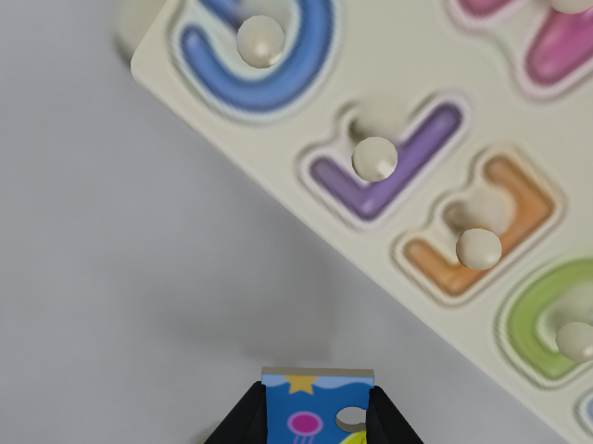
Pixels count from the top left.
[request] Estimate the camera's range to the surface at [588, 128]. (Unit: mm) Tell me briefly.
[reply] Maybe 96 mm.
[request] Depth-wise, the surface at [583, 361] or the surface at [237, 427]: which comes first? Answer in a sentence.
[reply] The surface at [237, 427] is closest.
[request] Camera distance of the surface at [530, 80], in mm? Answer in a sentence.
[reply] That's 94 mm.
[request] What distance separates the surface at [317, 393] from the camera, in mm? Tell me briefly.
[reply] 100 mm.
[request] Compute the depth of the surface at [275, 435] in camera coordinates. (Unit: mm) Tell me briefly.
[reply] Maybe 105 mm.
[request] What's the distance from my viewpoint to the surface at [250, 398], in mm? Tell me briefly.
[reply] 92 mm, roughly.
